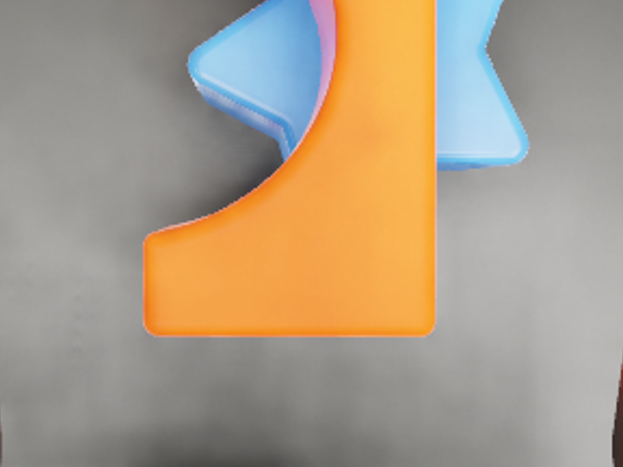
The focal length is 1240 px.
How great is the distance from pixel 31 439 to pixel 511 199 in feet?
0.272

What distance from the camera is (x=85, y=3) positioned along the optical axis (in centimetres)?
19.0

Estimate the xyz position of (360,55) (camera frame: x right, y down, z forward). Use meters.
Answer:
(0.005, -0.018, 0.122)

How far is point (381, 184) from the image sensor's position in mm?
123

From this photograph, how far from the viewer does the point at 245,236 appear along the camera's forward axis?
0.122m

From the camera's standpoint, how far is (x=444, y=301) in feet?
0.635

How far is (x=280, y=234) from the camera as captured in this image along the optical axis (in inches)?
4.82

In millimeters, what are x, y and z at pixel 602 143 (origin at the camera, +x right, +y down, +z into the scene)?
(45, -14, 194)

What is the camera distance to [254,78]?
0.151 metres

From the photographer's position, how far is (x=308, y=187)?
122 millimetres

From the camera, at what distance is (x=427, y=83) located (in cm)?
12.3

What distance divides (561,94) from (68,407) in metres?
0.090

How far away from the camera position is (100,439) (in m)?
0.192

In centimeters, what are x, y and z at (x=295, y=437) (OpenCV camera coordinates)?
(-0.3, 3.2, 19.3)
